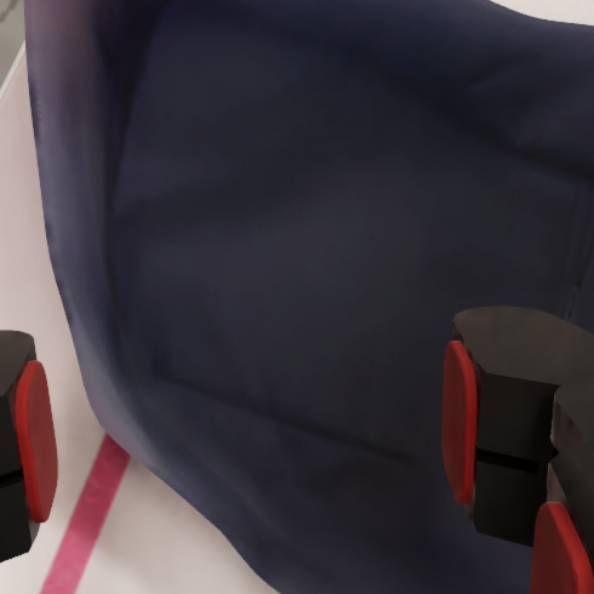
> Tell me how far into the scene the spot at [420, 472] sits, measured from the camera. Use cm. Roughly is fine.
37 centimeters
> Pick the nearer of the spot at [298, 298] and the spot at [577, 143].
The spot at [298, 298]
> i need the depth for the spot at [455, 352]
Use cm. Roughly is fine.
18 centimeters
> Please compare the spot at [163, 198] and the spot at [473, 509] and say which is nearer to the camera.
The spot at [473, 509]
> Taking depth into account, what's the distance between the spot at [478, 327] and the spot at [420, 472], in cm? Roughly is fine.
19 centimeters
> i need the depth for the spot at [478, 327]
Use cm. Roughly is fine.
19 centimeters
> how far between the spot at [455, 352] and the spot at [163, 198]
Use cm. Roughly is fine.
19 centimeters
